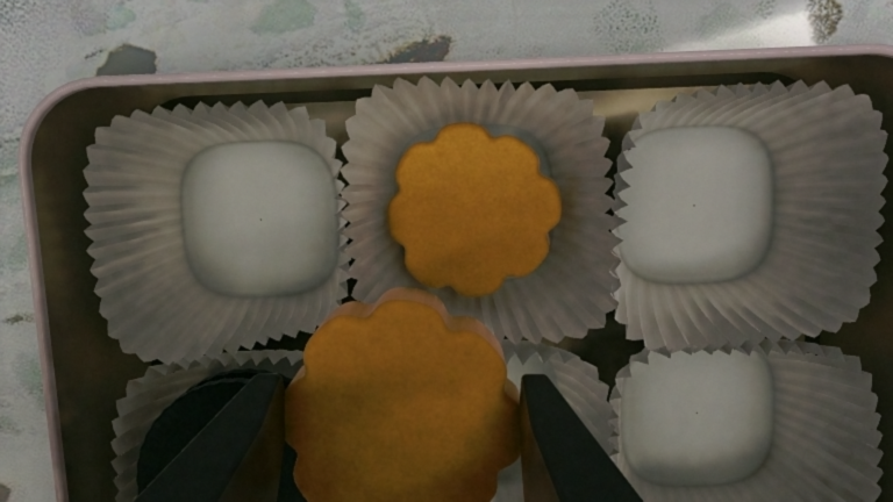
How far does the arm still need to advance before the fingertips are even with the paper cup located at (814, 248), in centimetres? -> 5.8 centimetres
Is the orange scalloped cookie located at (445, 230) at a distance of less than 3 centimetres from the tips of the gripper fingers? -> Nope
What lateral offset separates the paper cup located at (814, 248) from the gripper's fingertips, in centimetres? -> 9.7 centimetres right
